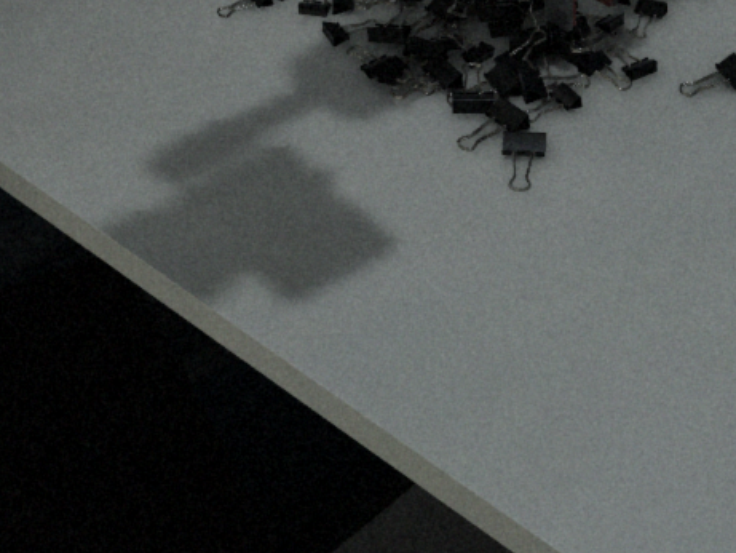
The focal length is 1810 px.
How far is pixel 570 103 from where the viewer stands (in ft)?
3.50

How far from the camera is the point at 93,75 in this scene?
1.13m

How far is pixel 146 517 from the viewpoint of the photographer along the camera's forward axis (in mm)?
1420

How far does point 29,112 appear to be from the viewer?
1107mm

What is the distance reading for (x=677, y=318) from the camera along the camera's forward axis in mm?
934

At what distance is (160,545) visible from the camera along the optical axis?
139.8 centimetres

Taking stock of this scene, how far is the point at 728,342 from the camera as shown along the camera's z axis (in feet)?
3.02

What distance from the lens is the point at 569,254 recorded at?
3.206 feet

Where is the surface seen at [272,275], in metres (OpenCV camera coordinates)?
(-0.051, -0.001, 0.982)

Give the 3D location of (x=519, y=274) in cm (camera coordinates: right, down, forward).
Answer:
(8.1, -0.1, 96.9)

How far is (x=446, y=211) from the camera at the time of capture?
101.1cm
